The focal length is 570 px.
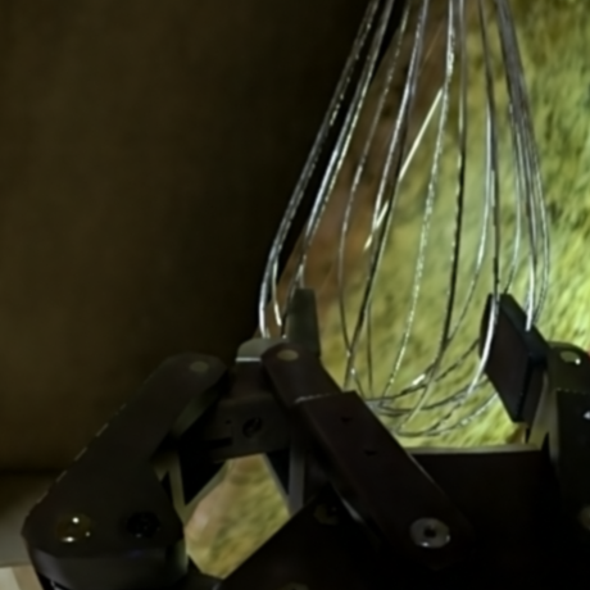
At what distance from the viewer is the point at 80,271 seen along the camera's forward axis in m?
0.365

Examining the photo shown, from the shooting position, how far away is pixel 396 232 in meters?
0.268

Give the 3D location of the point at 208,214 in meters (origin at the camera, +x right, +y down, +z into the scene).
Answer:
(-0.063, -0.058, 0.406)

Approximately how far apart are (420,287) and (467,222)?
0.045m

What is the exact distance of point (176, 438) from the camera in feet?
0.321

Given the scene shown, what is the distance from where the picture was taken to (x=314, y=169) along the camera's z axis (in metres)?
0.444

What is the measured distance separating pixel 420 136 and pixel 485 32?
0.136 metres

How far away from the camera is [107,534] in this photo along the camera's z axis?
0.071 meters

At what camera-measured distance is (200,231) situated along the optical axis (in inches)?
16.10

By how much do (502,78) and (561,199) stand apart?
5.41 inches

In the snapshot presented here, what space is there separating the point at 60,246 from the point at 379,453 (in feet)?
1.032

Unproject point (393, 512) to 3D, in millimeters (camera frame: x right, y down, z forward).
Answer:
(13, 29, 73)

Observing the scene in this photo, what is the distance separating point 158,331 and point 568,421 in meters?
0.374

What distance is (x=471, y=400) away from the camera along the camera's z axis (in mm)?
433

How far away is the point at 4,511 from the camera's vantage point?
1.205ft

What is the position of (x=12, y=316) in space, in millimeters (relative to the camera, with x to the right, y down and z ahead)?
(-188, 15, 348)

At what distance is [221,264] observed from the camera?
43.6cm

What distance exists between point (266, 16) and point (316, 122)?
0.097 m
